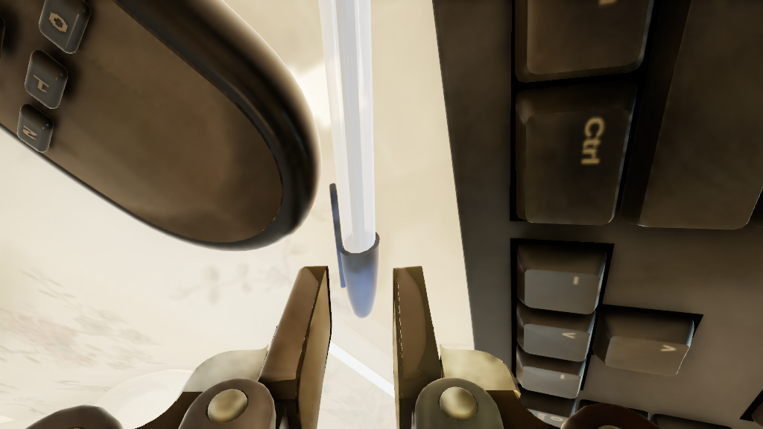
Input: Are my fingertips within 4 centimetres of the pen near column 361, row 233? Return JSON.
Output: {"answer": true}
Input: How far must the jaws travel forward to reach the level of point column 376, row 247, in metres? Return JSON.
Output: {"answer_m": 0.013}
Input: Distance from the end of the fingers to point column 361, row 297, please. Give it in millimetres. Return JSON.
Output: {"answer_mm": 20}
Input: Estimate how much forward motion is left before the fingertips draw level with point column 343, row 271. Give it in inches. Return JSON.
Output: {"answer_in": 0.5}
